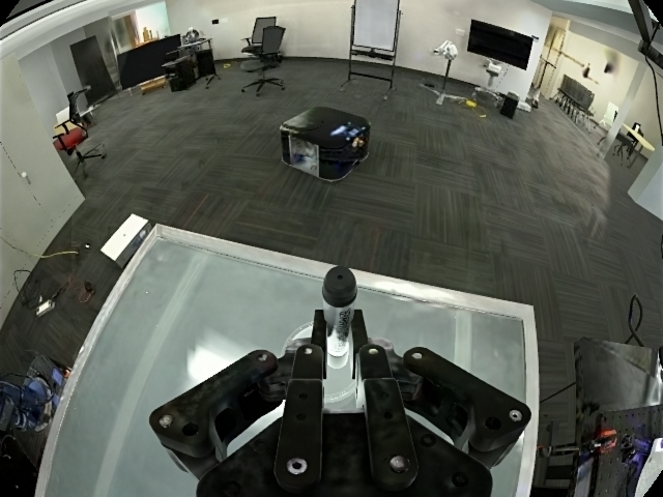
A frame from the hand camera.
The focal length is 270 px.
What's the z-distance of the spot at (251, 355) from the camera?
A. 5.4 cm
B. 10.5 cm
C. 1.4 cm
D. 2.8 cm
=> B.
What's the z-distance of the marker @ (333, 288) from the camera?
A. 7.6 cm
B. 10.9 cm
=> B.
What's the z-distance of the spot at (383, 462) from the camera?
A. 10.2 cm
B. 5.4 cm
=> B.
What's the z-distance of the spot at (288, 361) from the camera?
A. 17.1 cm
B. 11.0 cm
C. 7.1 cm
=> B.
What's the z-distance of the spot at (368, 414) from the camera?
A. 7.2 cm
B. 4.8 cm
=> A.
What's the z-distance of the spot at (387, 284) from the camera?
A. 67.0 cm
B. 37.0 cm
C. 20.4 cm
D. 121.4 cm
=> B.
